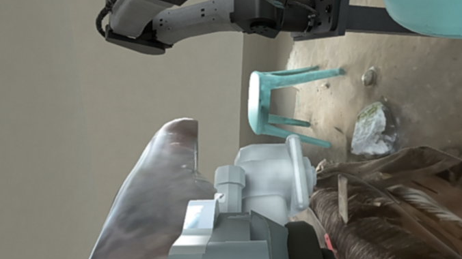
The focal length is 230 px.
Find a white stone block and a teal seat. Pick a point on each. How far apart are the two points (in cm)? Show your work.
White stone block: pixel (368, 135), depth ≈ 77.8 cm
Teal seat: pixel (258, 123), depth ≈ 112.8 cm
Difference across the image ≈ 36.5 cm
Depth difference = 112.8 − 77.8 = 35.0 cm
Straight-line distance = √(difference across the image² + depth difference²) = √(36.5² + 35.0²) = 50.6 cm
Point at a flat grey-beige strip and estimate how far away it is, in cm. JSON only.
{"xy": [342, 201], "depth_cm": 38.3}
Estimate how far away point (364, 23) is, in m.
0.451
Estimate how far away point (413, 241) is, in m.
0.319
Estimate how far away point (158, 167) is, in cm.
51.7
